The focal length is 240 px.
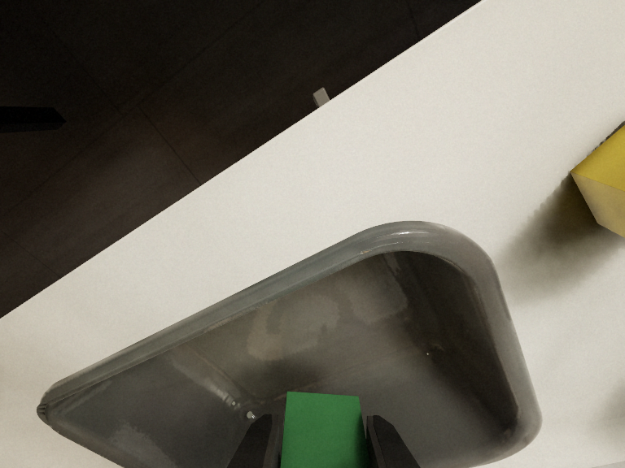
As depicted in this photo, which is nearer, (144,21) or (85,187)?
(144,21)

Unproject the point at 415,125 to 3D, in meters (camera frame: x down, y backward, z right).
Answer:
(-0.032, -0.071, 0.030)

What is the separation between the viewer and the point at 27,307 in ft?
0.343

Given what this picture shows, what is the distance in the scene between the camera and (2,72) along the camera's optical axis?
540 mm

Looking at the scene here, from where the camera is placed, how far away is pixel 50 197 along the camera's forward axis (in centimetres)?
66.8

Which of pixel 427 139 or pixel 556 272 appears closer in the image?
pixel 427 139

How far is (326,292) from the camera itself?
173 millimetres

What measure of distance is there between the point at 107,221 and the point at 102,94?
1.090 ft

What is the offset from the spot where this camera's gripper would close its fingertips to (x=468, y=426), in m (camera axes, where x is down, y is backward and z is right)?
(0.029, -0.043, 0.095)

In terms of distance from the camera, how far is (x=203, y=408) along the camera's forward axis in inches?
7.91

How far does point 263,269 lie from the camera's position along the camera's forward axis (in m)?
0.094

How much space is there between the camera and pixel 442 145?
7.4 centimetres

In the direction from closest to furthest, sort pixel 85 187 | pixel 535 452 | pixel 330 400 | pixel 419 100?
pixel 419 100
pixel 330 400
pixel 535 452
pixel 85 187

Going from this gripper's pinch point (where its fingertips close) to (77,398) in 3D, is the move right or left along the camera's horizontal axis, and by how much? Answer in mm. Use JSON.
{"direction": "left", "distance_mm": 142}

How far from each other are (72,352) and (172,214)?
97 mm

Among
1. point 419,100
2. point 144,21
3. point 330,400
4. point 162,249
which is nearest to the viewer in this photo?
point 419,100

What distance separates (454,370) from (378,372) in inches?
2.25

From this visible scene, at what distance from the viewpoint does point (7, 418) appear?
0.143 metres

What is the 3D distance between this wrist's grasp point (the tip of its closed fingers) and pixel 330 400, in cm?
1.5

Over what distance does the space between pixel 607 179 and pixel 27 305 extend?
0.209 m

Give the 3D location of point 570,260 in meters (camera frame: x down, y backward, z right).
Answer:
(0.010, -0.091, 0.096)

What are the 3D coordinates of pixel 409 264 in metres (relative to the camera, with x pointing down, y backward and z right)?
(0.019, -0.151, 0.060)

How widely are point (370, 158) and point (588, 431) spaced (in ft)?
0.688

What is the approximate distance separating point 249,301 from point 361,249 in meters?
0.047

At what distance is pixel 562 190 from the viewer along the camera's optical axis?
0.260 feet

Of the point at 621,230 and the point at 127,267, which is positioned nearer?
the point at 621,230

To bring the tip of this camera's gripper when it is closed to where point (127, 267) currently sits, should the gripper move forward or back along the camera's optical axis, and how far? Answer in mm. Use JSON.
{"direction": "back", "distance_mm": 19}
